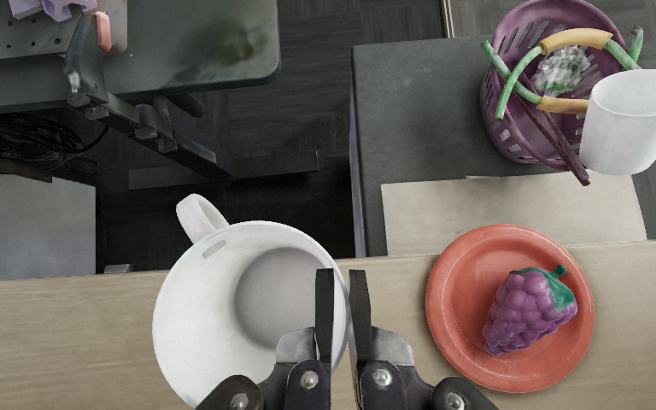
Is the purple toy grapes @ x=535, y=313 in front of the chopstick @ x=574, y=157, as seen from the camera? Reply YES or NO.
YES
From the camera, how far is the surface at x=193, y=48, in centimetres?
Roughly 31.3 cm.
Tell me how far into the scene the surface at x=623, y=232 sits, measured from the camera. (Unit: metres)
Approximately 0.426 m.
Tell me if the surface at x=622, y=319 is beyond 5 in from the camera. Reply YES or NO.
YES
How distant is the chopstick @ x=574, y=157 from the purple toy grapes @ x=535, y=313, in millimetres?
They're about 225 mm apart.
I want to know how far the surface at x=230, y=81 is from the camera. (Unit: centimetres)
Depth: 30.7 cm.
